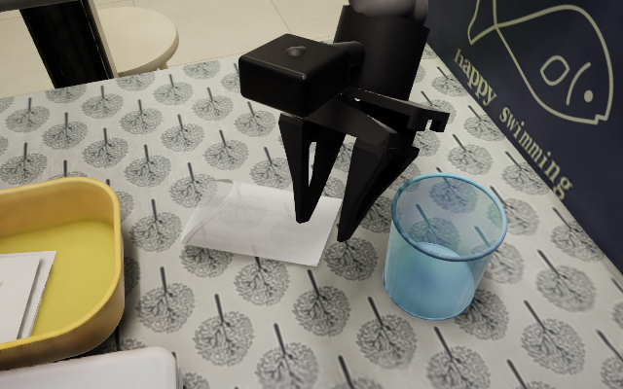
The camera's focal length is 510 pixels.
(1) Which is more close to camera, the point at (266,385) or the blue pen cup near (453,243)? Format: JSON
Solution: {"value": "point at (266,385)"}
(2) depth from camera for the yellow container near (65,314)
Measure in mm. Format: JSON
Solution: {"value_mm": 451}
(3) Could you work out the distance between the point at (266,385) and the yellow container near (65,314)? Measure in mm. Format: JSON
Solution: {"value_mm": 190}
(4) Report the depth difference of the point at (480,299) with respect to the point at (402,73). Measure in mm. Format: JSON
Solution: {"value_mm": 157}
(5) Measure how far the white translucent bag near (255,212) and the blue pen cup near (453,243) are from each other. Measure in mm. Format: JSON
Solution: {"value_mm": 190}
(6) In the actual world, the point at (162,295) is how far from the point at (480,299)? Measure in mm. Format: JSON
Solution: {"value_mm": 289}
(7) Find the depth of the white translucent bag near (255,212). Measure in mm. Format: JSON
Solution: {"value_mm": 452}
